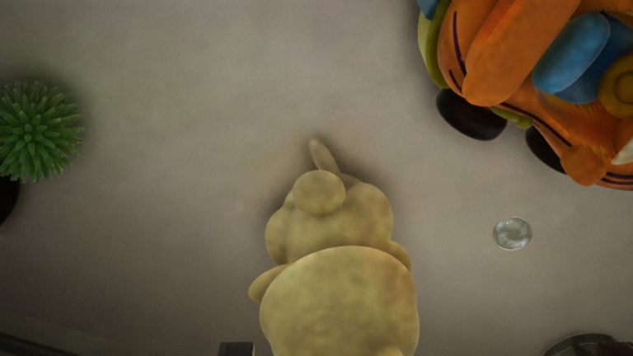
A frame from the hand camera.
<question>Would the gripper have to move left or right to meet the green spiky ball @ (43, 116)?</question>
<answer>Relative to the gripper, the green spiky ball @ (43, 116) is on the left.</answer>
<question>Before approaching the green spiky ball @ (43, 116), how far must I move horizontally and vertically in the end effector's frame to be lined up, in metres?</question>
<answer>To line the gripper up with the green spiky ball @ (43, 116) in its own frame, it should move 0.121 m left and 0.048 m up.</answer>
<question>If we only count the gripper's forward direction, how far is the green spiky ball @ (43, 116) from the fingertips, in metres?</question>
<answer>Counting only the direction the gripper points, the green spiky ball @ (43, 116) is ahead of the jaw tips by 0.112 m.</answer>
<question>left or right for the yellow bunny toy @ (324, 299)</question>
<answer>Compared with the jaws, the yellow bunny toy @ (324, 299) is off to the left.</answer>
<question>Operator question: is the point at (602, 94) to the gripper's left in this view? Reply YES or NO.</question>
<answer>NO</answer>
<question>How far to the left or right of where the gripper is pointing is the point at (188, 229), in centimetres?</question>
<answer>With respect to the gripper tips, the lateral displacement of the point at (188, 229) is 7.6 cm left.</answer>
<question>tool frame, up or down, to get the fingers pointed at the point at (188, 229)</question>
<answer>In the tool frame, pointing straight at the point at (188, 229) requires the gripper to move down.</answer>
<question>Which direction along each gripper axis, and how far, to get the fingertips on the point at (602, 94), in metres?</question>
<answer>The TCP reaches the point at (602, 94) after a tool-frame translation of 0.076 m right, 0.058 m up and 0.078 m forward.</answer>
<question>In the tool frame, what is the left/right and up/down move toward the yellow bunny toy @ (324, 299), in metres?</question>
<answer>The sideways and vertical offset from the gripper's axis to the yellow bunny toy @ (324, 299) is 0.018 m left and 0.013 m down.</answer>
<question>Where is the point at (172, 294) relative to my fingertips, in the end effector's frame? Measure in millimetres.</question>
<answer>In the end effector's own frame, reaching the point at (172, 294) takes a move of 88 mm left, 49 mm down and 182 mm forward.</answer>
